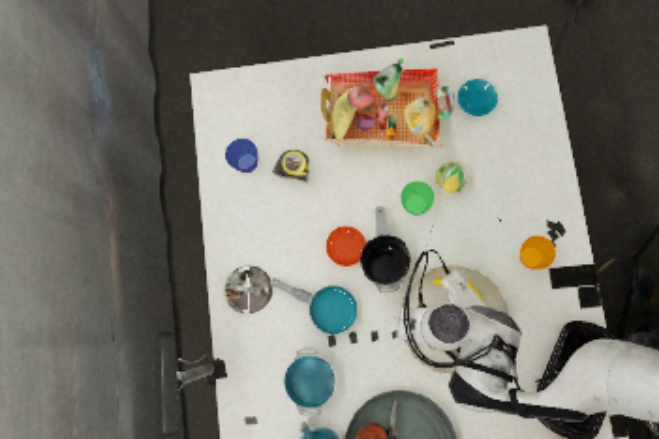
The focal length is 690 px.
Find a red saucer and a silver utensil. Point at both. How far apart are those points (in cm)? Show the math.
Red saucer: at (338, 250), depth ≈ 164.5 cm
Silver utensil: at (250, 280), depth ≈ 163.4 cm
Gap across the image ≈ 22.1 cm
Depth gap = 164.5 - 163.4 = 1.1 cm
Total distance = sqrt(gap across the image^2 + depth gap^2) = sqrt(22.1^2 + 1.1^2) = 22.1 cm
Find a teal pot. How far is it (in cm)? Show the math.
Location: (306, 389)
Opposite edges: (295, 403), (323, 360)
Size in the image = sqrt((323 - 295)^2 + (403 - 360)^2) = 51 px
True size ≈ 11.5 cm
Distance from the camera = focal length * true size / size in the image = 690 * 11.5 / 51 = 155.6 cm
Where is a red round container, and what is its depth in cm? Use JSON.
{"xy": [372, 432], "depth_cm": 153.4}
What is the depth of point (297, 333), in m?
1.614
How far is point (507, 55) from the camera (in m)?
1.720
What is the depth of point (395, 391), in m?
1.538
